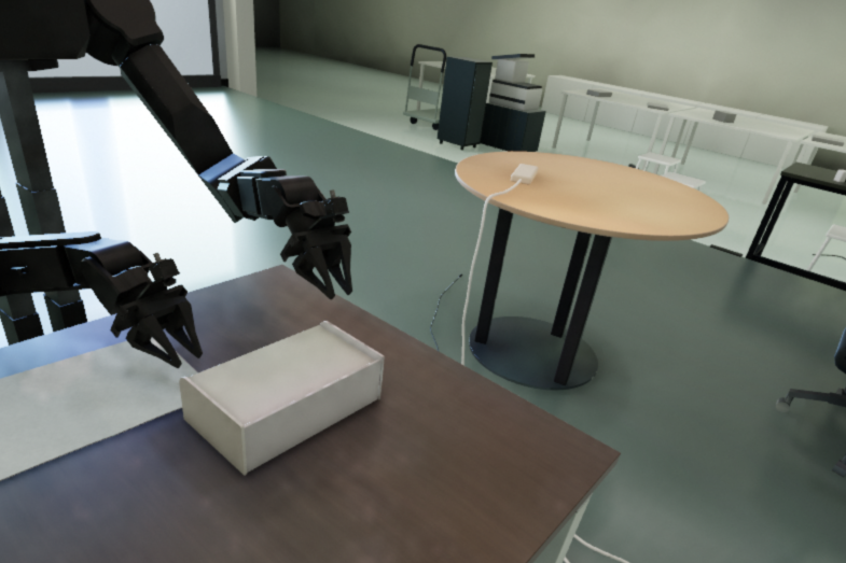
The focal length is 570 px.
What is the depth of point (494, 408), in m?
0.89
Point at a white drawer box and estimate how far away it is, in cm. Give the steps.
Location: (261, 385)
Edges: (200, 433), (362, 342)
Size in the image = √((362 - 200)² + (433 - 342)²) = 186 px
Physical size ≈ 26.1 cm
Depth = focal length × physical size / size in the image = 570 × 26.1 / 186 = 80.0 cm
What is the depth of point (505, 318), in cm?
270.5
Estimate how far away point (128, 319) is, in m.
0.80
